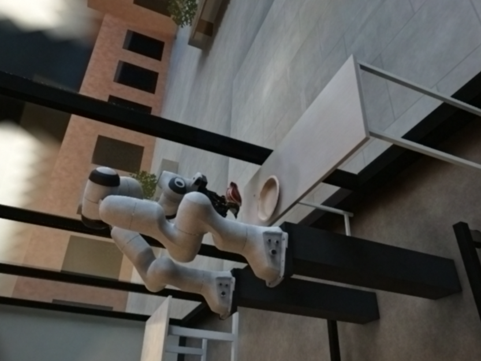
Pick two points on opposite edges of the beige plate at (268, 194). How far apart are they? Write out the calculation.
Real span ≈ 21.8 cm
Opposite edges: (263, 221), (274, 175)
Span in the image = √((274 - 263)² + (221 - 175)²) = 47 px
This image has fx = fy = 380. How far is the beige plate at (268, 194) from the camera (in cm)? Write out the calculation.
Depth = focal length × real span / span in the image = 380 × 21.8 / 47 = 176.3 cm
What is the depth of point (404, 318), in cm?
182.2
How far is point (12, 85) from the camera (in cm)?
165.3
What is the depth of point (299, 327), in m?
2.68
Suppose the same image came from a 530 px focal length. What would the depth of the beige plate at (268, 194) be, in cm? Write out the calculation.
Depth = focal length × real span / span in the image = 530 × 21.8 / 47 = 245.8 cm
